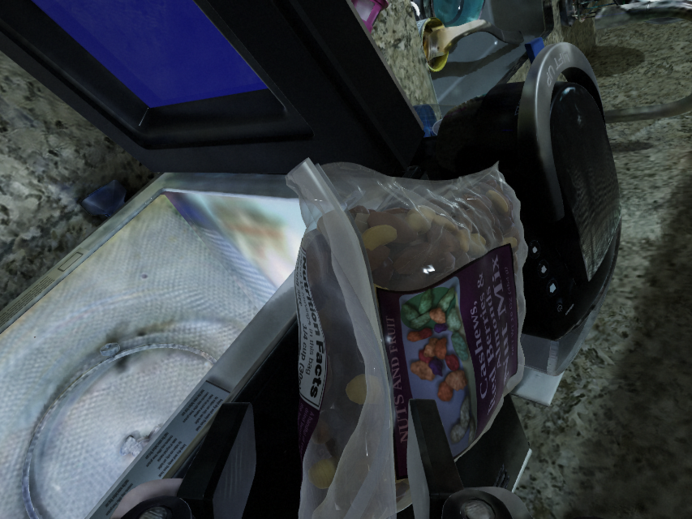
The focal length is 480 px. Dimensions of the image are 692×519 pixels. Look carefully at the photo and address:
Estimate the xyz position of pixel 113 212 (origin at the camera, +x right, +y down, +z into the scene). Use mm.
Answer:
(-190, -38, 393)

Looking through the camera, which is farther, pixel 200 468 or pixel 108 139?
pixel 108 139

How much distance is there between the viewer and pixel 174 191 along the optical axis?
1.229 ft

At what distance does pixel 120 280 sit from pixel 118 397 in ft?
0.322

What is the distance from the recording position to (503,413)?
1.191ft

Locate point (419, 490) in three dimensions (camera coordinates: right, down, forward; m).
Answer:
(0.016, 0.050, 0.104)

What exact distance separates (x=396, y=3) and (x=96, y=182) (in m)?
0.471

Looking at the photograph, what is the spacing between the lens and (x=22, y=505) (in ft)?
1.138

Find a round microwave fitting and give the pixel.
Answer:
(114, 349)

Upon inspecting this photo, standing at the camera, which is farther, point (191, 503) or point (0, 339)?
point (0, 339)

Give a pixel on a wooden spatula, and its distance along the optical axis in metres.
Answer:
(449,38), 0.843 metres

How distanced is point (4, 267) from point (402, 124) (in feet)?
1.058

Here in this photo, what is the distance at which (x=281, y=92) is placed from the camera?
0.726 ft

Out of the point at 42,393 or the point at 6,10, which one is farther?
the point at 42,393

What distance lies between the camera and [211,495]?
0.090 meters

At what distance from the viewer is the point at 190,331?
1.400 ft

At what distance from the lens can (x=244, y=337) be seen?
0.206 m

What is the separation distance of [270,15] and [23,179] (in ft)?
0.947

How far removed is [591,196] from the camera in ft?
1.284
